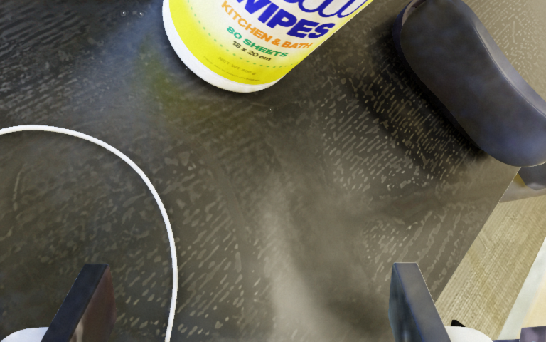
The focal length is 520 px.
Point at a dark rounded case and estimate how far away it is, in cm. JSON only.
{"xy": [421, 32], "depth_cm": 41.9}
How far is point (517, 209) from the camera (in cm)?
168.5
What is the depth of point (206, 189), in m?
0.350
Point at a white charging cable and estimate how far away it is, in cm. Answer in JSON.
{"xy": [24, 127], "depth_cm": 30.0}
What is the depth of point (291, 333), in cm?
35.2
